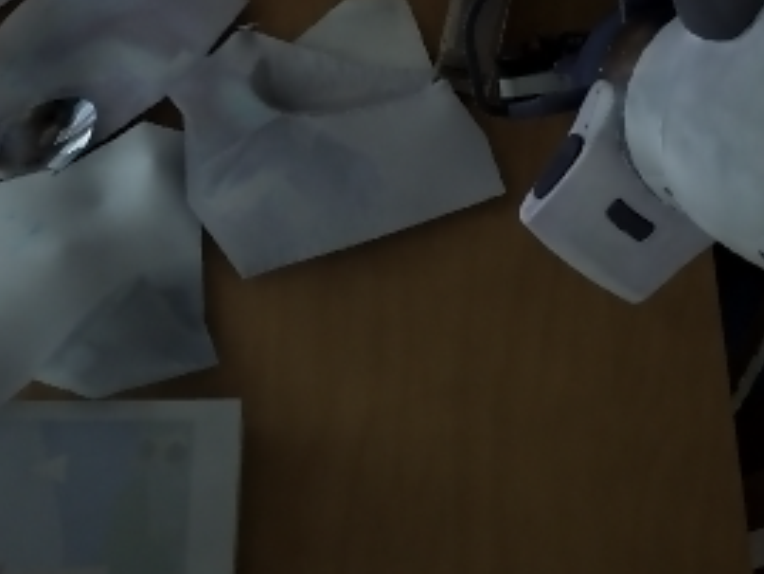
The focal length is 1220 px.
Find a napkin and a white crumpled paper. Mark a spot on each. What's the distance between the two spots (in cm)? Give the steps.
Napkin: pixel (399, 143), depth ≈ 68.5 cm
White crumpled paper: pixel (117, 52), depth ≈ 70.9 cm
Gap across the image ≈ 17.1 cm
Depth gap = 70.9 − 68.5 = 2.4 cm
Distance = √(gap across the image² + depth gap²) = √(17.1² + 2.4²) = 17.3 cm
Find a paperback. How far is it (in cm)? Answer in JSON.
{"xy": [109, 529], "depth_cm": 57.0}
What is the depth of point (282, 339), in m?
0.644
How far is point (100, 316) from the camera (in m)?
0.610
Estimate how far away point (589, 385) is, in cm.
63.7
